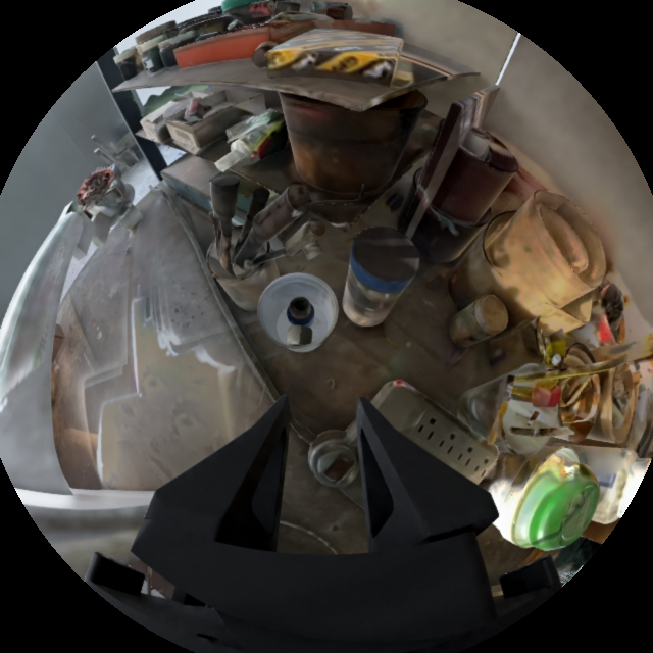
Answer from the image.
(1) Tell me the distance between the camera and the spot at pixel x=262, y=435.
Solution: 2.7 inches
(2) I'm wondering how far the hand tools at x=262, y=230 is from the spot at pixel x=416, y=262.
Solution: 4.3 inches
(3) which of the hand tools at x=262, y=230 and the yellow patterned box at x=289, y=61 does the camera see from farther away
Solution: The hand tools
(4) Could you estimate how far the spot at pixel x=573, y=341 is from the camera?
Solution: 7.7 inches
